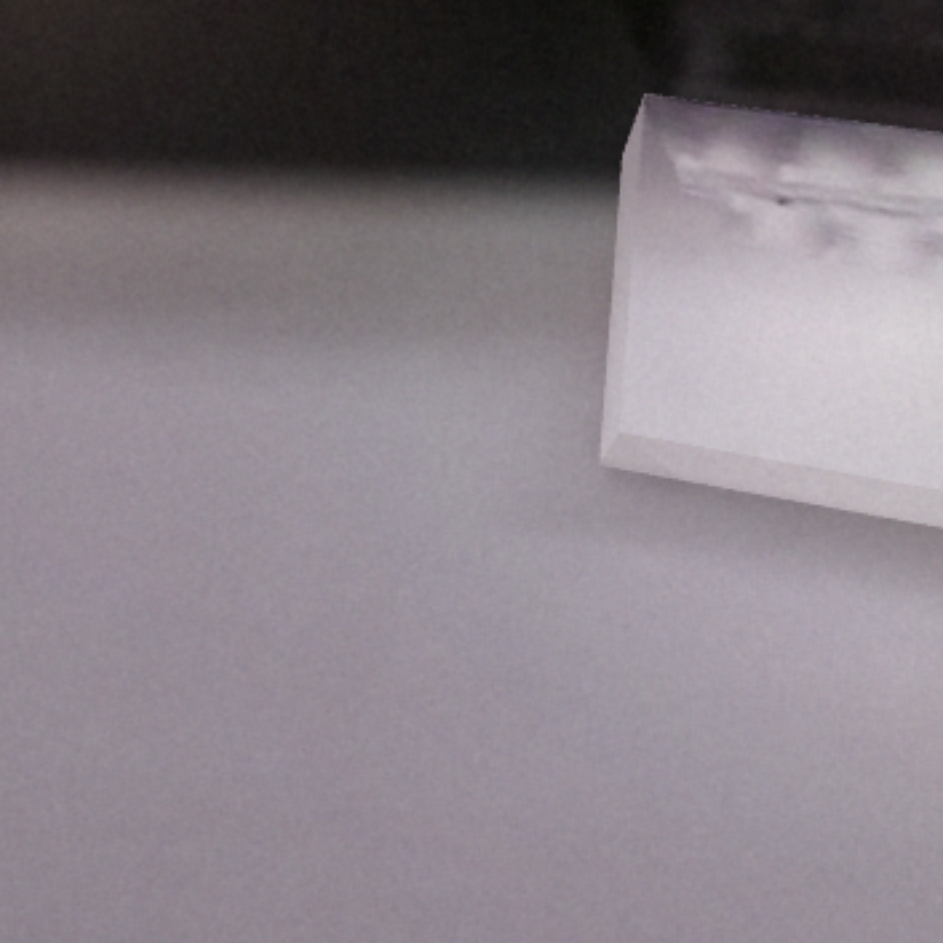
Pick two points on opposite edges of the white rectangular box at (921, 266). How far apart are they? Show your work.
Real size ≈ 17.2 cm
Edge pixels: (888, 518), (939, 131)
Apparent size = √((939 - 888)² + (518 - 131)²) = 390 px
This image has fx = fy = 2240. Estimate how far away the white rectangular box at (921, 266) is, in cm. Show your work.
Depth = focal length × real size / apparent size = 2240 × 17.2 / 390 = 98.8 cm
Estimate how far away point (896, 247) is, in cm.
95.1
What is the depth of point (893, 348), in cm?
94.3
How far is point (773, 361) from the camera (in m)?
0.94
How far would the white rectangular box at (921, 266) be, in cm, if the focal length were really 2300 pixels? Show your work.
Depth = focal length × real size / apparent size = 2300 × 17.2 / 390 = 101.4 cm
